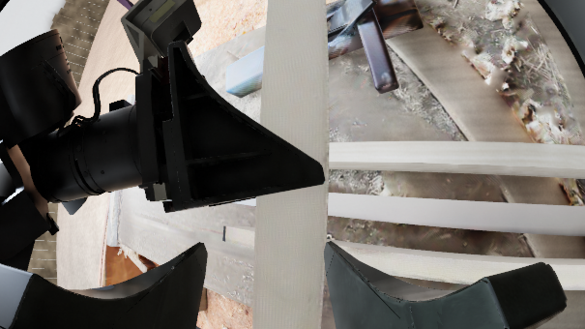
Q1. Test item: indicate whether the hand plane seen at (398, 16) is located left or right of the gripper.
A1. Right

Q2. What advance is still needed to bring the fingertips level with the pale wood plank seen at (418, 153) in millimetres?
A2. 131 mm

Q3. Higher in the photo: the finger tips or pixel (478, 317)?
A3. The finger tips

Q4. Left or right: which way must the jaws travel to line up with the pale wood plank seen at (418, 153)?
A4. Right

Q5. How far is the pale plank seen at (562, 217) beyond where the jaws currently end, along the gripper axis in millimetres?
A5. 13 mm

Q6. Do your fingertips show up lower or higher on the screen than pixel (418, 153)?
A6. Lower

